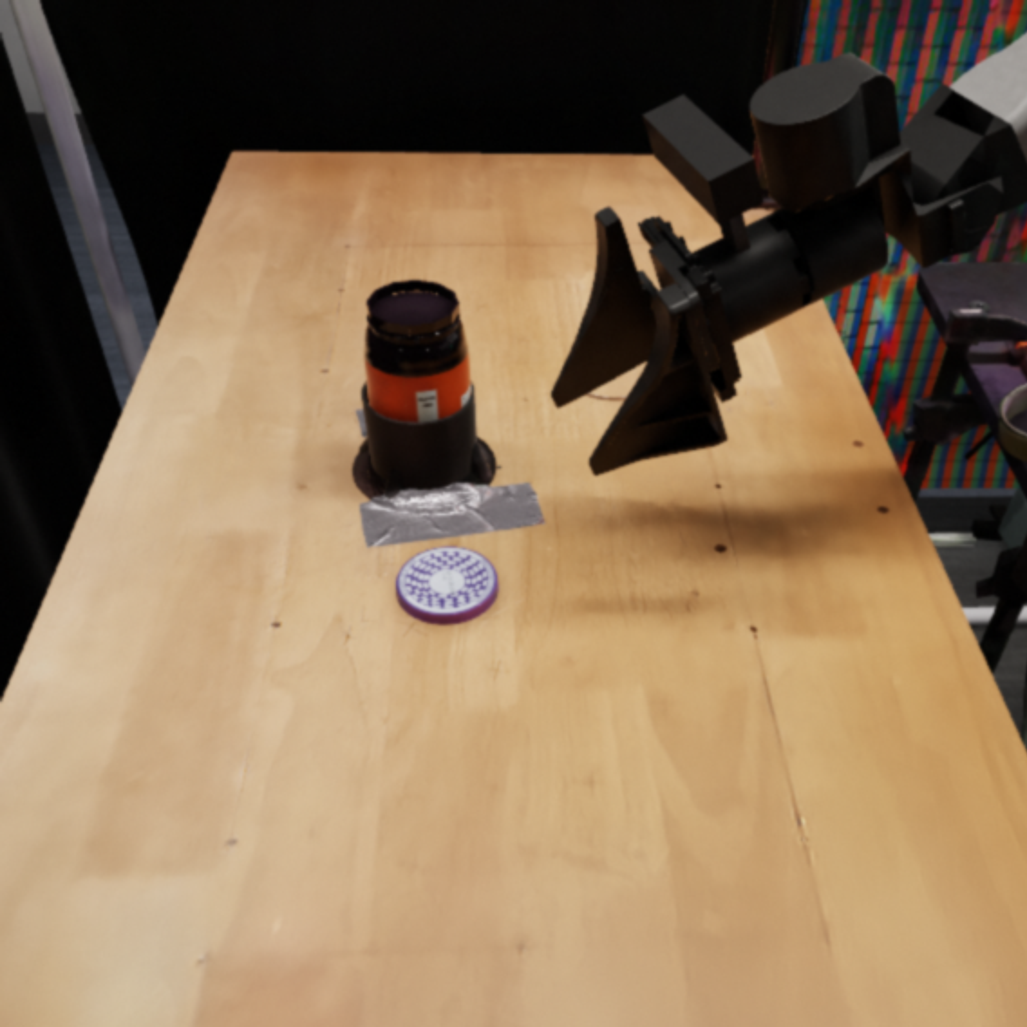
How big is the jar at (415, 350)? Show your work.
Physical size ≈ 9.6 cm
Edges: (409, 280), (423, 421)
Apparent size = √((423 - 409)² + (421 - 280)²) = 142 px
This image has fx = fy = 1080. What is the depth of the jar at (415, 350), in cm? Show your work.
Depth = focal length × physical size / apparent size = 1080 × 9.6 / 142 = 73.0 cm
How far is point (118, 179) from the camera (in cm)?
120.8
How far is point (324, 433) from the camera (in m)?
0.83
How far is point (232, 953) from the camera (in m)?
0.52
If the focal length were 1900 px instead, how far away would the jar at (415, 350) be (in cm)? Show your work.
Depth = focal length × physical size / apparent size = 1900 × 9.6 / 142 = 128.5 cm
